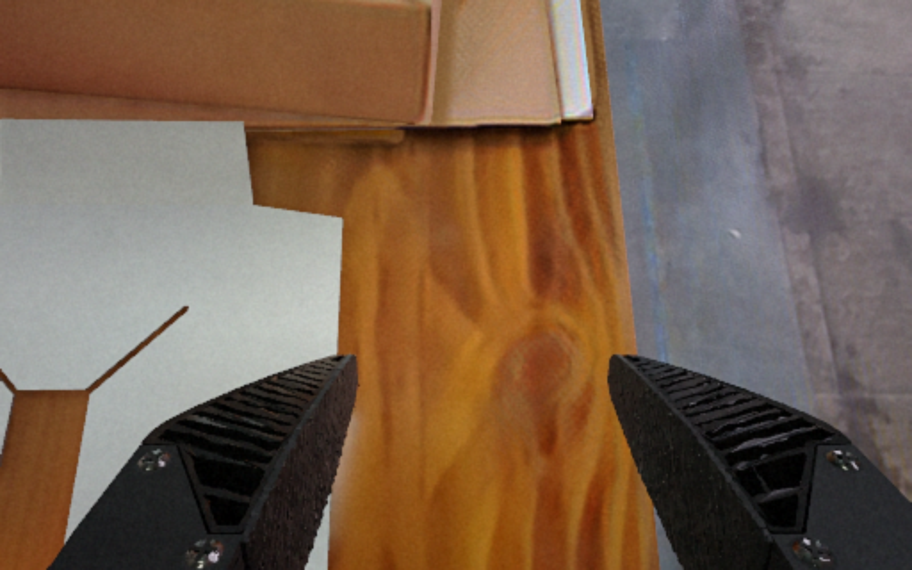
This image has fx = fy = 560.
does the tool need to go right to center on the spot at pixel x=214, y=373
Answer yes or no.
No
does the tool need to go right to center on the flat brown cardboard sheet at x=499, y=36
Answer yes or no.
Yes
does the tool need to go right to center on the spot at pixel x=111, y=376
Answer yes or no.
No
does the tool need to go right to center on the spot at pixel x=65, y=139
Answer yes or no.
No
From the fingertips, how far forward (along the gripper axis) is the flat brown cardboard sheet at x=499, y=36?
13.3 cm
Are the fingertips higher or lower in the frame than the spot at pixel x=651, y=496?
Higher
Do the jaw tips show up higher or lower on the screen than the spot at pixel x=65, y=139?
Lower
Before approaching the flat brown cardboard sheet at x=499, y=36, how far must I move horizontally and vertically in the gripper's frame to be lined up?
1.2 cm right; 8.4 cm up
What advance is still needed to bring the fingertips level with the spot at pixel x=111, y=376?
3.9 cm
